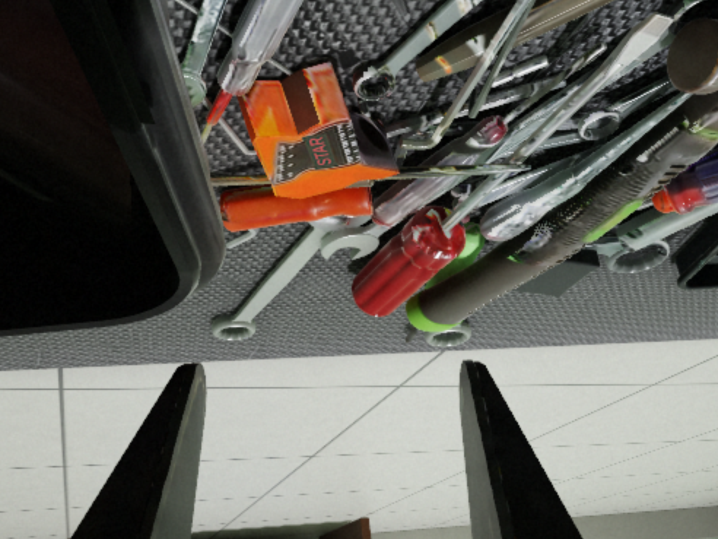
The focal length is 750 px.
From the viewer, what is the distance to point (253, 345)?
0.551 meters

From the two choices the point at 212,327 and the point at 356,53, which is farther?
the point at 212,327

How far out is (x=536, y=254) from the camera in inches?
14.75

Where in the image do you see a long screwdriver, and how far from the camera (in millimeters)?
(399, 281), 398 millimeters

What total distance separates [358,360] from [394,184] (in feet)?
0.949

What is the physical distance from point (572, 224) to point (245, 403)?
428 millimetres

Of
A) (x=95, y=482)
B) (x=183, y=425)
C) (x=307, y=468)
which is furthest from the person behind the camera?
(x=307, y=468)

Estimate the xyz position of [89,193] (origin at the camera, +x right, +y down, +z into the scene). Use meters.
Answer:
(-0.063, -0.018, 0.175)

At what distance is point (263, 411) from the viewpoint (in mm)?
731

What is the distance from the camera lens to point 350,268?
0.449m

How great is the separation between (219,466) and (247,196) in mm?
685

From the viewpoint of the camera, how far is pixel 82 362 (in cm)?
54.4

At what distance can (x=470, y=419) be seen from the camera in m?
0.088

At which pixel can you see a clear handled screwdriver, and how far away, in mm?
(263,18), 241 mm

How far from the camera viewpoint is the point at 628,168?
1.080ft

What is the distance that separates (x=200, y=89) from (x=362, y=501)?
1221 mm

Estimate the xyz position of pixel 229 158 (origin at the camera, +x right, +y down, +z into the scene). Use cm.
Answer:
(-5.7, -4.9, 33.2)

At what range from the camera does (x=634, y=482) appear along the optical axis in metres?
1.575

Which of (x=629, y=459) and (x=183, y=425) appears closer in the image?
(x=183, y=425)
